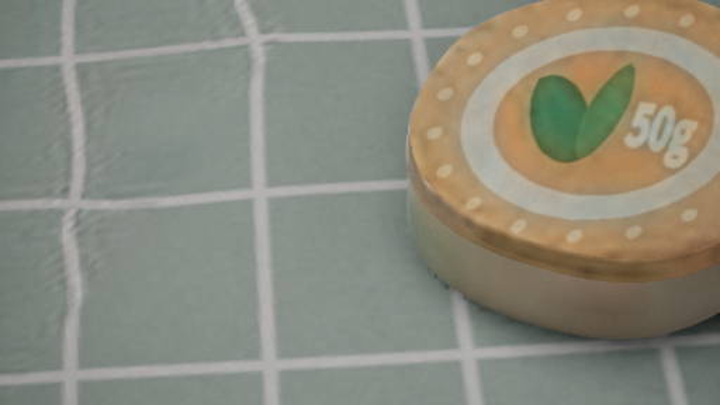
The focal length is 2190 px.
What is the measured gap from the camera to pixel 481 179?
0.42 meters

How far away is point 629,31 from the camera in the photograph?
45.1 centimetres

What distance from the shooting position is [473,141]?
428 mm

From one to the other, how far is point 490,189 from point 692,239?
0.04 m

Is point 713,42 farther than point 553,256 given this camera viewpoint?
Yes

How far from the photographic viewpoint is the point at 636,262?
40.6cm

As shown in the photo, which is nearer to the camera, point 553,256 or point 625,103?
point 553,256

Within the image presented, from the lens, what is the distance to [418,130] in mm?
431

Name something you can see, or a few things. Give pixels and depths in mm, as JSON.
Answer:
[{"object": "oval container", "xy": [502, 283], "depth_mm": 421}]

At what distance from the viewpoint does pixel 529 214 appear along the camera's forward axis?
41.4 centimetres

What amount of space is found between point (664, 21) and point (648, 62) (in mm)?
13

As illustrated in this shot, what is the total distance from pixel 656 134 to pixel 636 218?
0.02 meters

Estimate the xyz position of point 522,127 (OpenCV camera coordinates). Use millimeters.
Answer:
(32, -15, 431)

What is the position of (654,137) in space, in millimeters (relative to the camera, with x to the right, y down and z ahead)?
(58, -13, 428)

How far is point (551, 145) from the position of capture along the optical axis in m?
0.43

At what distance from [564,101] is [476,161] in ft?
0.08

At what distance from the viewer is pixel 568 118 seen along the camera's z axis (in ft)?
1.42
